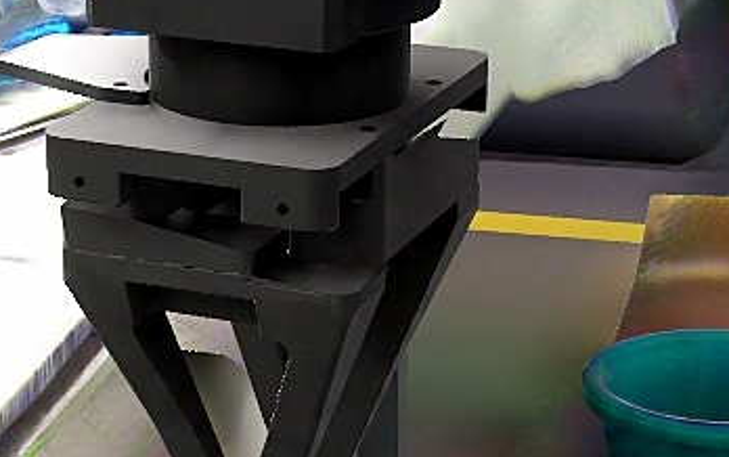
Input: Does the camera see the surface at x=208, y=361 at a greater distance than the surface at x=145, y=101? True or false?
Output: true
Input: What distance separates the surface at x=499, y=82 from the camera? Answer in a sentence.
Output: I'd say 1511 mm.
Input: how far is the surface at x=208, y=361 from the surface at x=376, y=7 in real life
Tell me briefly.
Output: Best guess: 460 mm.
Input: Could you estimate how far the surface at x=267, y=66 is from the camera? Answer in a sentence.
Output: It's about 510 mm away.
Input: How far is it from the surface at x=267, y=66 over to the surface at x=499, y=82? Answer in a sentence.
Output: I'd say 1008 mm.
Input: I'd like the distance from the camera to the surface at x=604, y=47. Tell me briefly.
Output: 1821 mm or so.
Input: Could you tell me how far apart the surface at x=145, y=101 and the surface at x=604, y=47 really are? Tell me briefly.
Output: Around 1316 mm, point to point.
